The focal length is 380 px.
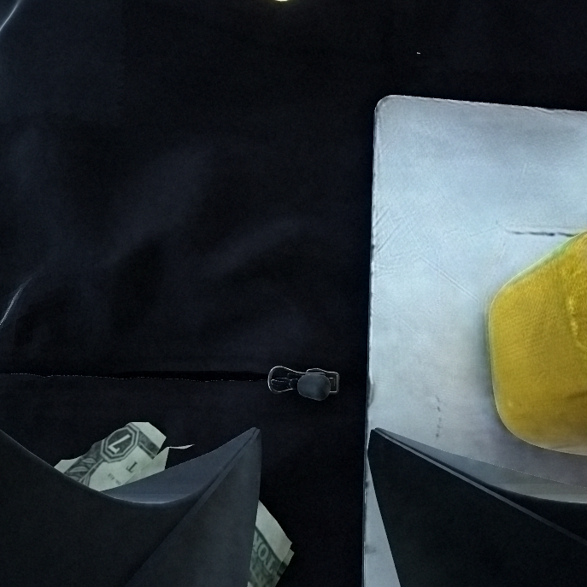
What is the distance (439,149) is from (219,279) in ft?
0.396

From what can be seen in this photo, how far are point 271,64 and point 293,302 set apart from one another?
11.4cm

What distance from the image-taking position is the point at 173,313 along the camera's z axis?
16.2cm

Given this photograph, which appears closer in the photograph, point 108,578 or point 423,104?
point 108,578

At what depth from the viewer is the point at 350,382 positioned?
0.153 meters

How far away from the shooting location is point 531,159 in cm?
18.0

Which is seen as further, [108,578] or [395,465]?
[395,465]

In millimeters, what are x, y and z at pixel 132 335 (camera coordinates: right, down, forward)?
(-70, 18, 161)

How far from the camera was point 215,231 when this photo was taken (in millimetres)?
163

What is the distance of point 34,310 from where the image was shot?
0.505 feet

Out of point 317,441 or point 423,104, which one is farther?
point 423,104

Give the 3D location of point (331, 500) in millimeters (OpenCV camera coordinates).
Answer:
(15, 80, 146)

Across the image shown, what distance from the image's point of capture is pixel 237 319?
160mm

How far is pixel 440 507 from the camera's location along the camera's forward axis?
0.064m

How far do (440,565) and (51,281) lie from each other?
16.7 centimetres

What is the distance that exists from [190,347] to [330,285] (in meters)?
0.067

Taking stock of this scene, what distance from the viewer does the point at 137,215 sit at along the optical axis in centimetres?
16.4

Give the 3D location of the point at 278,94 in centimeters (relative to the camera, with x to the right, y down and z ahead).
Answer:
(-0.7, -9.6, 18.3)

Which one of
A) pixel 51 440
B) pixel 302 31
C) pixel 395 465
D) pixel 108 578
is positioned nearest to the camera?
pixel 108 578

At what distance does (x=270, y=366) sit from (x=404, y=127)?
0.429 ft

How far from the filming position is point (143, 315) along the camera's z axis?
16.1 cm

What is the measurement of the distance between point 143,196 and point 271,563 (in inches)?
6.10

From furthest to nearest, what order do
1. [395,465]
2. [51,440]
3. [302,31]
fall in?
[302,31], [51,440], [395,465]
